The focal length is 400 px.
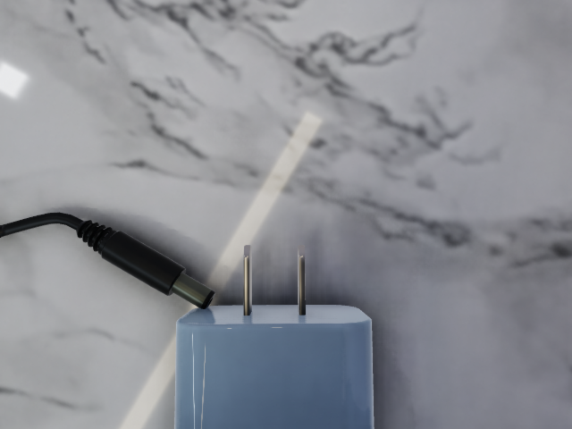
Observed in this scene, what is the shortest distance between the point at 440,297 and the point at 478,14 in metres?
0.081

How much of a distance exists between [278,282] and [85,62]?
0.269 ft

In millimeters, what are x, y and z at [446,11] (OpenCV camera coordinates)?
(46, -58, 115)

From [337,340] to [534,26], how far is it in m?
0.105

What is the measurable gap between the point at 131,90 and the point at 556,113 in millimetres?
119

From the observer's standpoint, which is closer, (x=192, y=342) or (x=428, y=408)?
(x=192, y=342)

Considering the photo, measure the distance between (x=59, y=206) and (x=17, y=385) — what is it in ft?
0.159

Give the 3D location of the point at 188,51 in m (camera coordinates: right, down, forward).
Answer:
(-0.028, -0.046, 0.113)

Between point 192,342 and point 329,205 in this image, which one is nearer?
point 192,342

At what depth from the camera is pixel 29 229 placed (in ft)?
0.349

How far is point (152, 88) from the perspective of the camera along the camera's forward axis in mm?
112

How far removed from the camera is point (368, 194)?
111mm

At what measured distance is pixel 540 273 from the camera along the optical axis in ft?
0.359

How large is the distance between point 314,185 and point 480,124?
1.96 inches

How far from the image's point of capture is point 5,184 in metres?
0.110

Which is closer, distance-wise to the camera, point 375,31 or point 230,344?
point 230,344

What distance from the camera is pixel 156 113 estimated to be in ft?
0.367

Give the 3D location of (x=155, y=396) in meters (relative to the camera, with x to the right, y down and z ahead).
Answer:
(-0.035, 0.048, 0.106)

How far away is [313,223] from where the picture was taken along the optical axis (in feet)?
0.361

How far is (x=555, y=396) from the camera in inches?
4.22

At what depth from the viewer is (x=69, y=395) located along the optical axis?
0.347 feet
